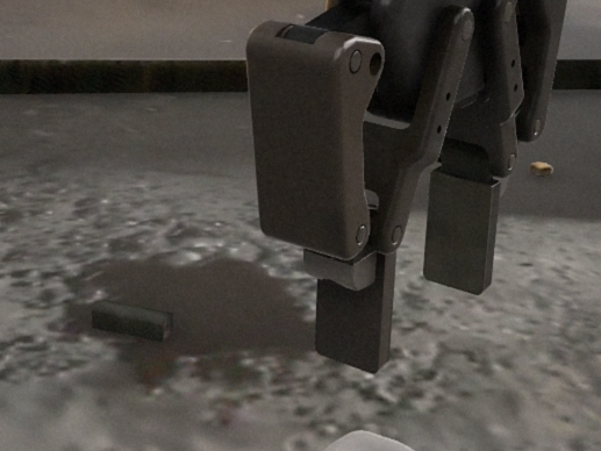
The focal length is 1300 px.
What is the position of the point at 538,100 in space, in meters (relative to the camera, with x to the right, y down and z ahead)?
(0.075, -0.040, 0.411)

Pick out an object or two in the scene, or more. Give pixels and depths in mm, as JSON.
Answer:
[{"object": "dark rectangular block", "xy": [163, 324], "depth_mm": 530}]

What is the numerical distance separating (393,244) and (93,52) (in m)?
0.51

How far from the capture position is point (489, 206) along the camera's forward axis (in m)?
0.40

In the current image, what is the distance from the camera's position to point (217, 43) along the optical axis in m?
0.86

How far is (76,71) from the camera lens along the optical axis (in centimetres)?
80.8

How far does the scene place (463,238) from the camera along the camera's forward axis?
16.25 inches

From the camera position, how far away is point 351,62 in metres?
0.30

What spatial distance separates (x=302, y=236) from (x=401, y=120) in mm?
47

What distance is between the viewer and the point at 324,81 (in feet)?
0.99

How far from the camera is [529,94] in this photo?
410mm

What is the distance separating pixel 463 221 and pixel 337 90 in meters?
0.12

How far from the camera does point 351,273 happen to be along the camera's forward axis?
0.34m

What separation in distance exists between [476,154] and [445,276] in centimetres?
4.3

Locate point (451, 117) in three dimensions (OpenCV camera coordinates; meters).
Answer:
(0.046, -0.033, 0.395)
